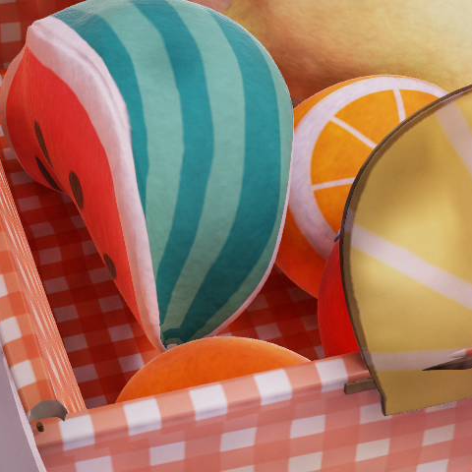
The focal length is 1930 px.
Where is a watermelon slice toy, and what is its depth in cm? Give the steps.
Pixel: (113, 79)
Opposite edges: (78, 212), (277, 67)
Size in the image = √((277 - 78)² + (212 - 67)²) = 246 px
Physical size ≈ 5.0 cm
Distance = focal length · physical size / size in the image = 1930 · 5.0 / 246 = 39.2 cm
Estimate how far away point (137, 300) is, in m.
0.366
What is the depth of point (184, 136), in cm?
36.8
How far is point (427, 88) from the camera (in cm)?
43.2
